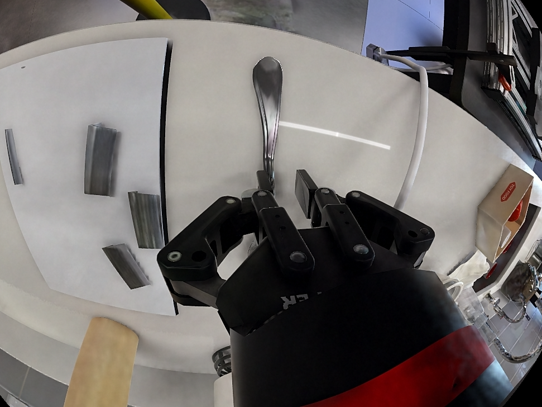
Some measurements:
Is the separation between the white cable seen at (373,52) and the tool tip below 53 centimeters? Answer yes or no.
yes
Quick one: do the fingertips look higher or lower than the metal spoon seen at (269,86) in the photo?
lower
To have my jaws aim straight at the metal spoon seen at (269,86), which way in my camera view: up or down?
up
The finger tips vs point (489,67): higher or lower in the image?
lower
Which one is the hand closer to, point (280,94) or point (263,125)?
point (263,125)
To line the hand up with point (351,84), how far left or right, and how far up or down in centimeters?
right by 6.0 centimeters, up by 7.8 centimeters
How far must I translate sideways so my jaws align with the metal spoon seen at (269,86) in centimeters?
left by 0.8 centimeters
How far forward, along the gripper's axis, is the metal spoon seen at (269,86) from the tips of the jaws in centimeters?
approx. 1.0 centimeters
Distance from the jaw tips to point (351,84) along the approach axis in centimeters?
approx. 1.4 centimeters
